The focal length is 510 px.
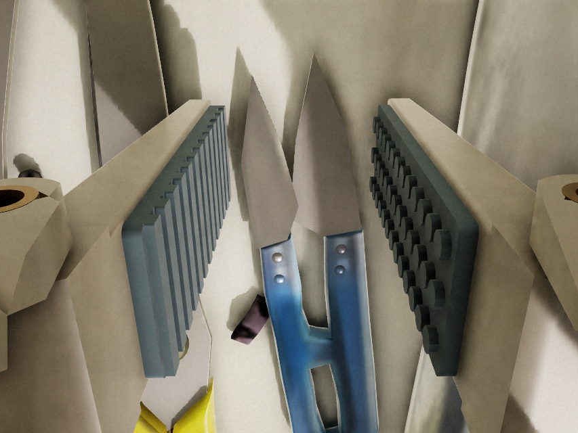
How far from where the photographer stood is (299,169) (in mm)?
109

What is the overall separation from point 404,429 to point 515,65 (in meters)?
0.097

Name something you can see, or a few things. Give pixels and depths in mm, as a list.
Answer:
- blue thread snips (295, 340): 121 mm
- dark purple-brown scrap (256, 311): 121 mm

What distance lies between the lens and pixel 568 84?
0.256 feet

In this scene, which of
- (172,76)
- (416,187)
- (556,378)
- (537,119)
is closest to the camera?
(556,378)

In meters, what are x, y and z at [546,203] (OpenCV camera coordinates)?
(0.019, -0.001, 0.037)

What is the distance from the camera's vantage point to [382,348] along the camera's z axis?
13.0 cm

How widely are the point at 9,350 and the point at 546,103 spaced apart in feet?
0.270

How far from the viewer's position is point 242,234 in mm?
118

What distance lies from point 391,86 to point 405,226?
0.050 metres

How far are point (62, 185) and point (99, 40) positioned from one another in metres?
0.034

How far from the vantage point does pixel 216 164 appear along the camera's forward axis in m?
0.086

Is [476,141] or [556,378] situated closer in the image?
[556,378]

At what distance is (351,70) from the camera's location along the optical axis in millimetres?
106

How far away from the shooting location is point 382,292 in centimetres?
12.4

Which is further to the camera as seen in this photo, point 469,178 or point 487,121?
point 487,121

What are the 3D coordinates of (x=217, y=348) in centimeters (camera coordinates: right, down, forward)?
(-1.8, 3.3, 12.7)

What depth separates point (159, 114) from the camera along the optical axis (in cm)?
10.0
